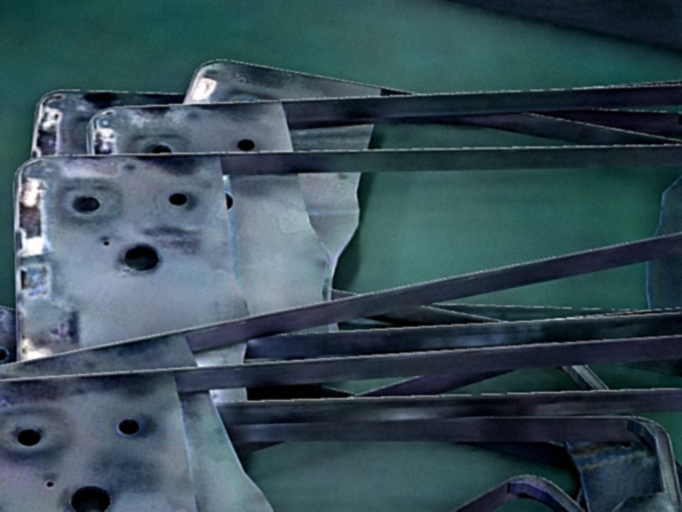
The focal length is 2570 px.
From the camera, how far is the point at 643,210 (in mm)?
634

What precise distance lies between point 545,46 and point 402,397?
0.176m

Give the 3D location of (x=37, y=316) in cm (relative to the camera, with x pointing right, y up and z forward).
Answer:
(-6.4, -1.3, 54.5)

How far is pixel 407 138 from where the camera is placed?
650mm

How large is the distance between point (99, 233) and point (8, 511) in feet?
0.306

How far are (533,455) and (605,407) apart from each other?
1.07 inches

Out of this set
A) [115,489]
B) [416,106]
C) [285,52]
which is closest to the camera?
[115,489]

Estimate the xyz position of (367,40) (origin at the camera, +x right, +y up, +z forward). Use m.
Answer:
(0.007, 0.057, 0.680)

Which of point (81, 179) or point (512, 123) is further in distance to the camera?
point (512, 123)

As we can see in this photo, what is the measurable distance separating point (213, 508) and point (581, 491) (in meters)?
0.091

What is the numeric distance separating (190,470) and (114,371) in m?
0.031

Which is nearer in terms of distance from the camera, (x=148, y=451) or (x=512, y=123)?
(x=148, y=451)

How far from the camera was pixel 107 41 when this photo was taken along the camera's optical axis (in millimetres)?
672

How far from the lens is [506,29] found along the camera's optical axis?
689mm

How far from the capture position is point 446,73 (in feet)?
2.204

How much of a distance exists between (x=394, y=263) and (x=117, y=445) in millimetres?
129

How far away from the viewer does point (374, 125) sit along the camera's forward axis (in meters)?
0.653

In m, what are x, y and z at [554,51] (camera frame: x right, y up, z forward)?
(0.057, 0.054, 0.683)

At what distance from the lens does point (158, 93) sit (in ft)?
2.116

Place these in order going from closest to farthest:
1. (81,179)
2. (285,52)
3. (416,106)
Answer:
(81,179) → (416,106) → (285,52)

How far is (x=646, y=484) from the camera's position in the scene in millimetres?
536

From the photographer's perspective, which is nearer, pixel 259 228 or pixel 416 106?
pixel 259 228

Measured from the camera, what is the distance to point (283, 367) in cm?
52.2
